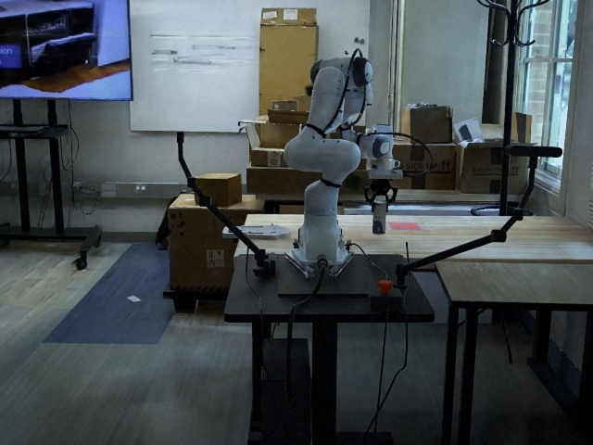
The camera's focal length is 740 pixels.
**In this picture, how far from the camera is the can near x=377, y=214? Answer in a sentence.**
The distance from the camera to the can near x=377, y=214 is 2.96 metres.

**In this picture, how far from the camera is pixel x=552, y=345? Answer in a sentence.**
The distance from the camera to pixel x=552, y=345 is 3.64 metres.

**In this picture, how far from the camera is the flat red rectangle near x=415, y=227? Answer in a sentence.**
The distance from the camera to the flat red rectangle near x=415, y=227 is 3.23 metres.

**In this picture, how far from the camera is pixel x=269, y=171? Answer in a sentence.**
The distance from the camera to pixel x=269, y=171 is 4.00 metres.

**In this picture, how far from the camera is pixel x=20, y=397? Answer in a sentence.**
The distance from the camera to pixel x=20, y=397 is 3.22 metres.

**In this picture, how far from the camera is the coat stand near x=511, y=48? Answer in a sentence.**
The distance from the camera to the coat stand near x=511, y=48 is 3.54 metres.

